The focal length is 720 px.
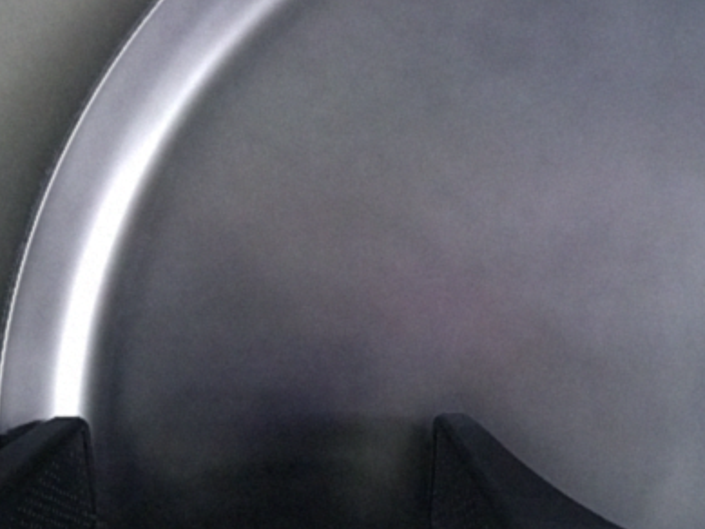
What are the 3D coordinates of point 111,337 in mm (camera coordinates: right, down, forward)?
(-47, 14, 136)

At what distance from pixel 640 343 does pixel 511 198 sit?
0.123 ft

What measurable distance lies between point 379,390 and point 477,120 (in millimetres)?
58

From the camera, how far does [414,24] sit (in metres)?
0.152

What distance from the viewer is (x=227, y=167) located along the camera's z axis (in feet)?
0.473

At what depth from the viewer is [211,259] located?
0.461ft

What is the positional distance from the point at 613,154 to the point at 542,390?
49mm

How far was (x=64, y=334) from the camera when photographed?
131mm

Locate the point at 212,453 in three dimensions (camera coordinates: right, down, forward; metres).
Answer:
(-0.027, 0.036, 0.133)

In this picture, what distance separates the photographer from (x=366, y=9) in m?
0.152

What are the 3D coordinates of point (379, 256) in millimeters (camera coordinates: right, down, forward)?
(5, -1, 142)

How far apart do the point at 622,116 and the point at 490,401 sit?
63 millimetres

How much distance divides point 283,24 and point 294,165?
0.097 feet

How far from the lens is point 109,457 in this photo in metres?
0.132

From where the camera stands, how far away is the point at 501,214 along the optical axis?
14.5 cm

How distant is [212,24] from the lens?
0.472 feet

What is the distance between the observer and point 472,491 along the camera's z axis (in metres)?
0.105
